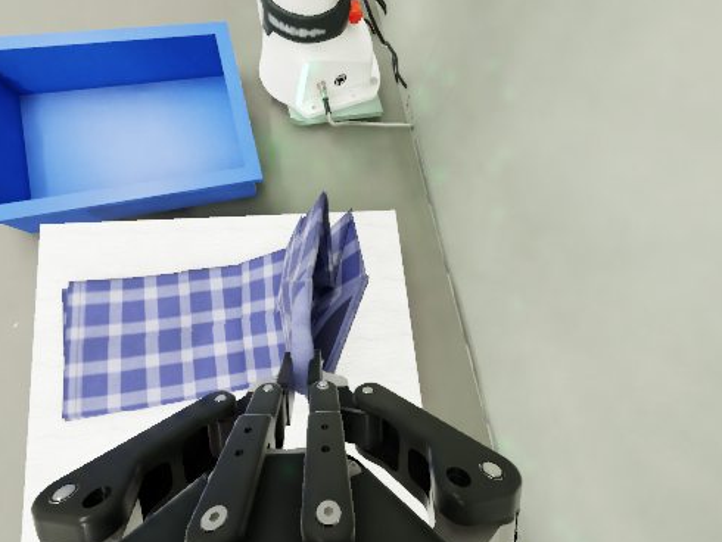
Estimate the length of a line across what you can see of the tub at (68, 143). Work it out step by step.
True size ≈ 27.9 cm
Opposite edges: (98, 29), (113, 219)
Size in pixels = √((113 - 98)² + (219 - 29)²) = 191 px
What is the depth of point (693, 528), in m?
0.232
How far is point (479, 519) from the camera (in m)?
0.067
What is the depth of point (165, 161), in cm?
46.5
